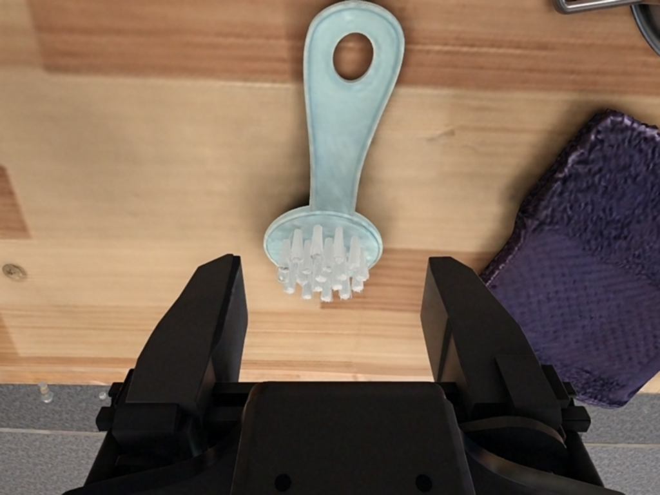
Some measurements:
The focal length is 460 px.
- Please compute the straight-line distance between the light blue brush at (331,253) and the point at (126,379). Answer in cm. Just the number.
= 7.3
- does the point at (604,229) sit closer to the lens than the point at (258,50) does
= no
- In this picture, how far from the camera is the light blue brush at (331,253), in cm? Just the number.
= 15.1
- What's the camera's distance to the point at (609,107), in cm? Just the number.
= 14.7
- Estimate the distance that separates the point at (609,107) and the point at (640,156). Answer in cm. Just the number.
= 1.9
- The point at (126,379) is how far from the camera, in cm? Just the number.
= 10.0
